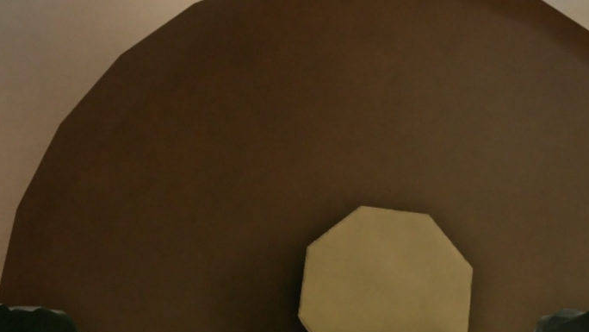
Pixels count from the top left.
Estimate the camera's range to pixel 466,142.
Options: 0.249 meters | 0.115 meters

0.115 meters

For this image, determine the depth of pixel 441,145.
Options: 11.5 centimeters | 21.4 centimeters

11.5 centimeters

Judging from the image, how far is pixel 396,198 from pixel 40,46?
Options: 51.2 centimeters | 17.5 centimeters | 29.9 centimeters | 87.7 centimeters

17.5 centimeters

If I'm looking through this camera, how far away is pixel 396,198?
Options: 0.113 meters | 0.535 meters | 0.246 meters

0.113 meters

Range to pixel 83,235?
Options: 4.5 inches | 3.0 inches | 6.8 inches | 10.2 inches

4.5 inches

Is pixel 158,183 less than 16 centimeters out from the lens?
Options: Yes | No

Yes

